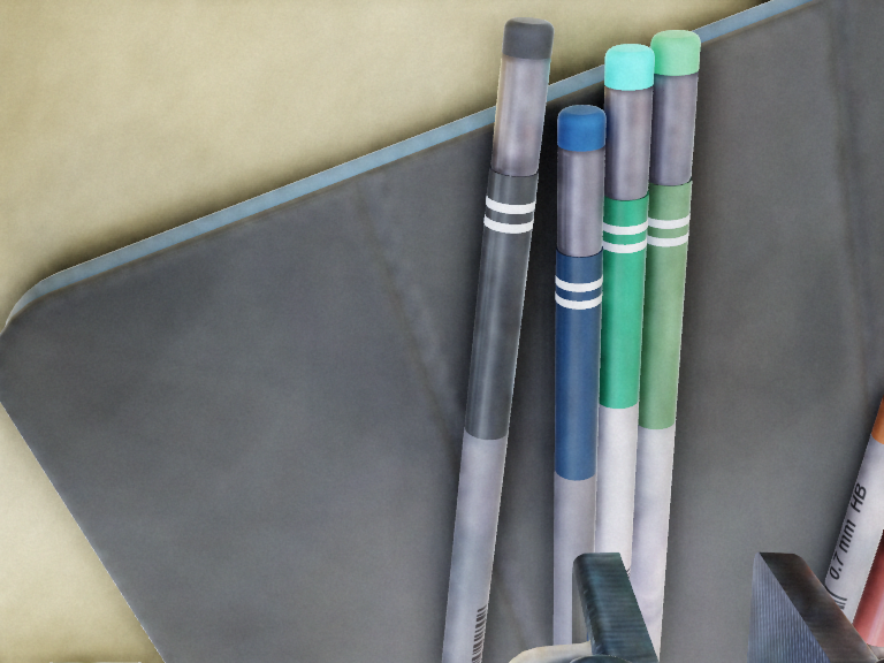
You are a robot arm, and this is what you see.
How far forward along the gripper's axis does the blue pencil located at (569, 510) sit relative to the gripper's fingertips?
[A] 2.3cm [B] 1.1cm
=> A
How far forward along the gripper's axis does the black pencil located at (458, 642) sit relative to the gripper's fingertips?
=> 2.5cm
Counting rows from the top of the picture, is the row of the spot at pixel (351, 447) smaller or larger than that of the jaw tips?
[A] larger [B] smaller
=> B
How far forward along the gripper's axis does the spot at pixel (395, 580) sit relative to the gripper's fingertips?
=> 2.4cm
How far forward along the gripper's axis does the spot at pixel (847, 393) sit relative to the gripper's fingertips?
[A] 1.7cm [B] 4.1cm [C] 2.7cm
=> B
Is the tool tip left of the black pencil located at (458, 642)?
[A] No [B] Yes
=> A
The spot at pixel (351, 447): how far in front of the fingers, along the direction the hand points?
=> 1.3cm
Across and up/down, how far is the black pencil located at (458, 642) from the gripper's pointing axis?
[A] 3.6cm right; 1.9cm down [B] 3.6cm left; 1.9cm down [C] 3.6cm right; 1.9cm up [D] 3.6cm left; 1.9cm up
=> B
